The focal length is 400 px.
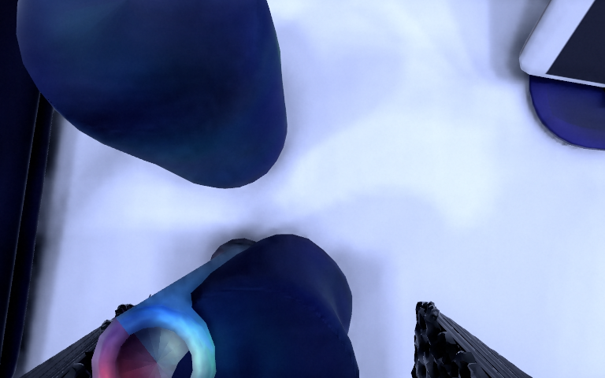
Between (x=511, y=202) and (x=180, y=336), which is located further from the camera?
(x=511, y=202)

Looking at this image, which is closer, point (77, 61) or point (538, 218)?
point (77, 61)

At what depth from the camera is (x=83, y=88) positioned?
6.2cm

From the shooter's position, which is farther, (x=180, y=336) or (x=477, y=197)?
(x=477, y=197)

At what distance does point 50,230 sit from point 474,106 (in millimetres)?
181

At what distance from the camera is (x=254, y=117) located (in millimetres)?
88

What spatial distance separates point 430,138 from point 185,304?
0.132 meters

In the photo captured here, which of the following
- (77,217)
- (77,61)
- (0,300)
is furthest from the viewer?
(77,217)

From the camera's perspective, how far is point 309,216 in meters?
0.166

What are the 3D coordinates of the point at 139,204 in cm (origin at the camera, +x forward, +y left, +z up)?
(16.5, 6.7, -0.6)

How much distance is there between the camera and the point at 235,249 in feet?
0.492

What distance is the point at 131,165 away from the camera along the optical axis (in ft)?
0.543

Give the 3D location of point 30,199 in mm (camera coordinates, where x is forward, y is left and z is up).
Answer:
(153, 103, -4)

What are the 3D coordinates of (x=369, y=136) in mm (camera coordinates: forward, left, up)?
(168, -28, 22)

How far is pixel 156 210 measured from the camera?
0.541ft

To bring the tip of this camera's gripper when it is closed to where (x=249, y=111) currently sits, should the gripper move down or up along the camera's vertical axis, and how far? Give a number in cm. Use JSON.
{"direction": "up", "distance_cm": 4.9}

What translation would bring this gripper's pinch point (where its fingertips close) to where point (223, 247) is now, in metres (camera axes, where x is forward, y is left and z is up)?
(0.060, 0.027, 0.010)

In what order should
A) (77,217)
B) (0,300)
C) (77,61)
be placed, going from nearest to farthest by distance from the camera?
(77,61) → (0,300) → (77,217)

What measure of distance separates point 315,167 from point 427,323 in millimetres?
91

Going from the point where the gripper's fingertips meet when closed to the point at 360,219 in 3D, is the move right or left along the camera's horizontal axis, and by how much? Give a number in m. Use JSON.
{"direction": "right", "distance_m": 0.028}

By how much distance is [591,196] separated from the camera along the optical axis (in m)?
0.169

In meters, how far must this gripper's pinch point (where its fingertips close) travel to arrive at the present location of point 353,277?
0.071

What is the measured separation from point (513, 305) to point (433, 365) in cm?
10.0

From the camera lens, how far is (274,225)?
16.6 centimetres

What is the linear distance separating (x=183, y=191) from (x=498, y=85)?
5.45 inches

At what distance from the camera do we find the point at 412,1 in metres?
0.172

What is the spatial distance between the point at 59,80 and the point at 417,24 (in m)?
0.148
